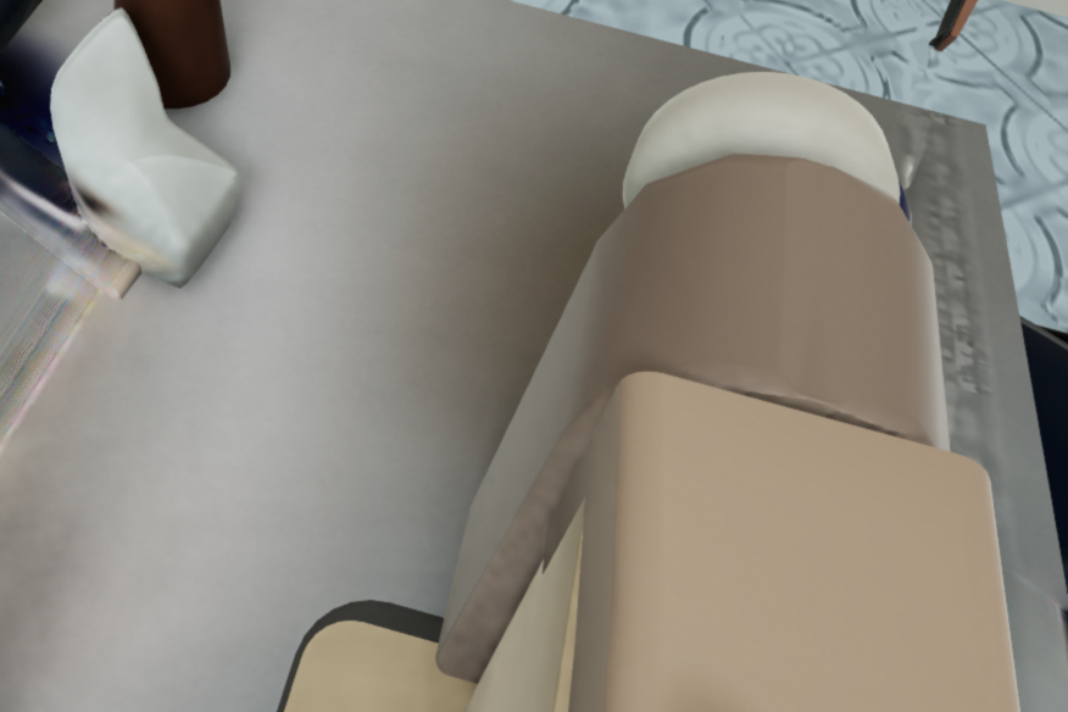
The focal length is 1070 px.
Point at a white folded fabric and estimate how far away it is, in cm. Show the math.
Position in the image: (150, 212)
Endpoints: (65, 60), (206, 258)
Apparent span = sqrt((206 - 65)^2 + (258 - 60)^2) = 243 px
Real span ≈ 10.8 cm
Distance = focal length * real span / apparent span = 1070 * 10.8 / 243 = 47.6 cm
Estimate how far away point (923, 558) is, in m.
0.197
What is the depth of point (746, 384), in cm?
21.9
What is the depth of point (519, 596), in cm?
31.8
